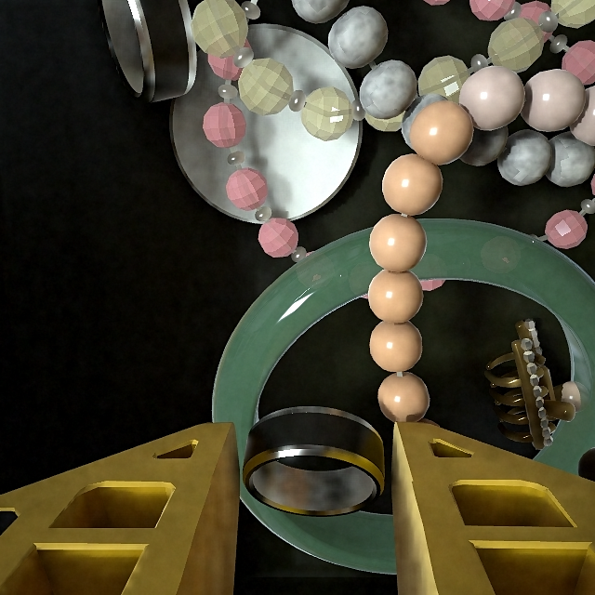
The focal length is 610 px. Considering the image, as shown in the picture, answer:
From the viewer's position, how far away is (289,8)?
3.91 inches

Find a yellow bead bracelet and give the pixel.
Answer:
[259,78]

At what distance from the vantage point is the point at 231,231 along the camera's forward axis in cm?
11.2

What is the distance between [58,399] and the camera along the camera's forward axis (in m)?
0.123

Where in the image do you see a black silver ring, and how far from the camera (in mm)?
(263, 481), 96 mm

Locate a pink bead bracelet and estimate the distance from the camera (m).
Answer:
[282,238], 0.101 m

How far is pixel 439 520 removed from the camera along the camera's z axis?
62 mm

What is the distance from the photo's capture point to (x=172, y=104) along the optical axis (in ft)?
0.328

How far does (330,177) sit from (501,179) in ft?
0.101

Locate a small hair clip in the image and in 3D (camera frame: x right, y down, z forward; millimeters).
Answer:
[535, 399], at (42, 18, 109)

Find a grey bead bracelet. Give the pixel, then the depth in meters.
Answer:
[352,50], 0.081 meters

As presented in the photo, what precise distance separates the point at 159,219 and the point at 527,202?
66 mm

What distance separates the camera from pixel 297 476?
0.331ft

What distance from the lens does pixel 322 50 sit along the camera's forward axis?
0.097 m

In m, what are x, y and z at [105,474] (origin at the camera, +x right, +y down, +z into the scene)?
(-0.023, 0.021, 0.074)

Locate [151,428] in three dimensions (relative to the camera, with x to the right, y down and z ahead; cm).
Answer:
(-3.0, 2.7, 12.5)

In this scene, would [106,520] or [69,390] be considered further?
[69,390]

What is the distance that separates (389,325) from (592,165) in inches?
1.51

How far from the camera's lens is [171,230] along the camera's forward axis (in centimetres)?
11.2

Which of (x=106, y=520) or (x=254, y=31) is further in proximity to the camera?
(x=254, y=31)

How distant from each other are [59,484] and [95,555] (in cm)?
1.5

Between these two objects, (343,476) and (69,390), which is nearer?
(343,476)
